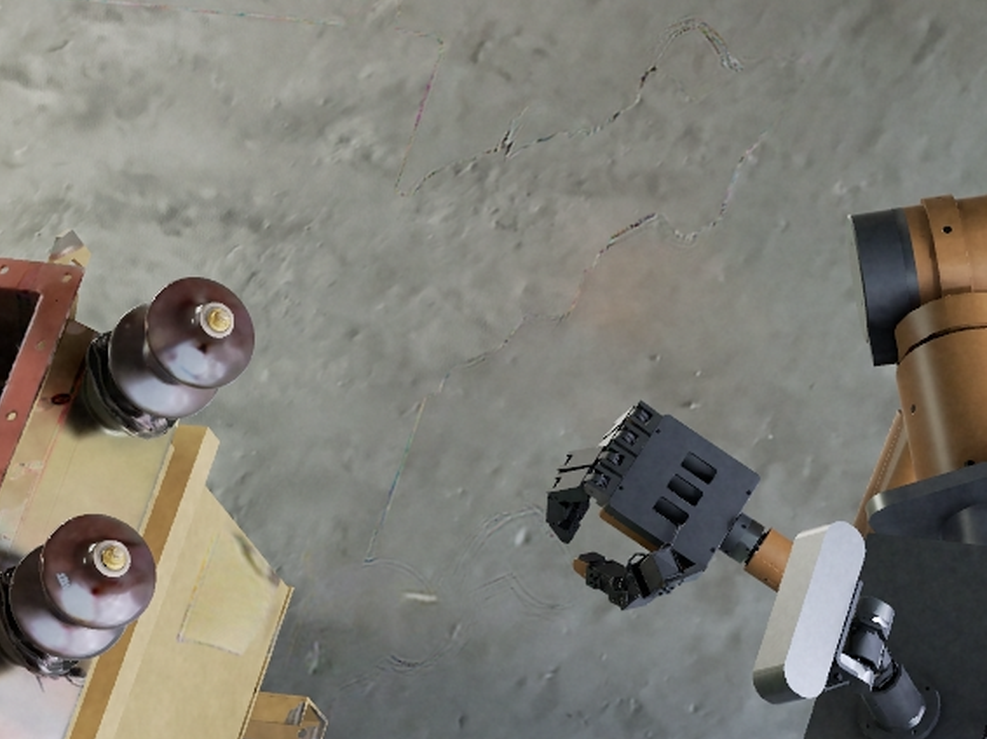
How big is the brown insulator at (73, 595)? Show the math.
True span: about 17.5 cm
Edge pixels: (29, 640), (137, 532)
Apparent span = sqrt((137 - 29)^2 + (640 - 532)^2) = 153 px
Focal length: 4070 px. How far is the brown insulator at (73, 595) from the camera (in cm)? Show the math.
Distance from the camera = focal length * true span / apparent span = 4070 * 17.5 / 153 = 465.5 cm
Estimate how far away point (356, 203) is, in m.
5.740
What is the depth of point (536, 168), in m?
5.646
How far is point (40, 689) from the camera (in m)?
4.669
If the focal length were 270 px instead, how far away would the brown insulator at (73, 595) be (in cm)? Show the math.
Distance from the camera = focal length * true span / apparent span = 270 * 17.5 / 153 = 30.9 cm
